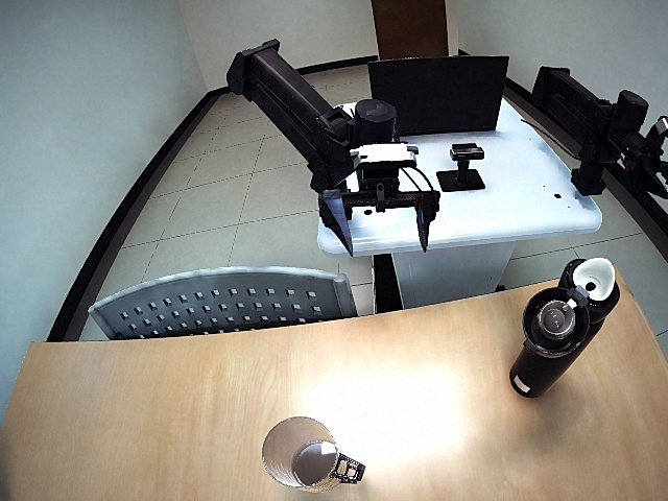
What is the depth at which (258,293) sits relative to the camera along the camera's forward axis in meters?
0.558

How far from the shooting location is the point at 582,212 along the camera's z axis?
0.627m

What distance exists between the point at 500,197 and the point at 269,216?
4.950 ft

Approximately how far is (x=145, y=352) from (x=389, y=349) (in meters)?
0.428

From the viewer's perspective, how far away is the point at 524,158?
2.624 ft

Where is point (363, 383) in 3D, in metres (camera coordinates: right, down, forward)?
(0.040, 0.181, 0.431)

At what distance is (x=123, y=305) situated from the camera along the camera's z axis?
0.559m

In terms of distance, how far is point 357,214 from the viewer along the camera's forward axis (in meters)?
0.743

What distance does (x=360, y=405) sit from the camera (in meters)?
0.410

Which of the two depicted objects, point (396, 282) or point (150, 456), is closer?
point (150, 456)

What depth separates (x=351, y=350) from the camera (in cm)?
47.2

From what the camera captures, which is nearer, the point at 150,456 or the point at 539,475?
the point at 539,475

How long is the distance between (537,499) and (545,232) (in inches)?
21.51

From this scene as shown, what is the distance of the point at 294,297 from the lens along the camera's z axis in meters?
0.548

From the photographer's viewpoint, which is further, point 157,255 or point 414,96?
point 157,255

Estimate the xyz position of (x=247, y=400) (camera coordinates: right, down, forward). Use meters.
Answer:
(-0.124, 0.215, 0.439)

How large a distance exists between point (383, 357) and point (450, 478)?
194 millimetres
